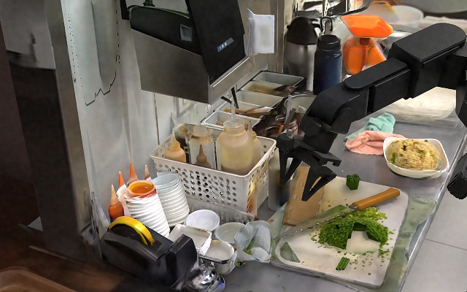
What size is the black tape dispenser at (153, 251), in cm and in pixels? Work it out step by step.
True span: about 19.6 cm
Edge pixels: (105, 232), (194, 268)
Apparent span = sqrt((194 - 105)^2 + (268 - 232)^2) = 96 px
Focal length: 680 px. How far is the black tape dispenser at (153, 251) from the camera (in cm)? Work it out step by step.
Depth = focal length * true span / apparent span = 680 * 19.6 / 96 = 138.8 cm
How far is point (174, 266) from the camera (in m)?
1.317
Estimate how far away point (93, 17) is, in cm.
128.7
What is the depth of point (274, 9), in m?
2.038
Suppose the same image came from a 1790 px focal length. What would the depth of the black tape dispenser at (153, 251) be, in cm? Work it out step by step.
Depth = focal length * true span / apparent span = 1790 * 19.6 / 96 = 365.5 cm
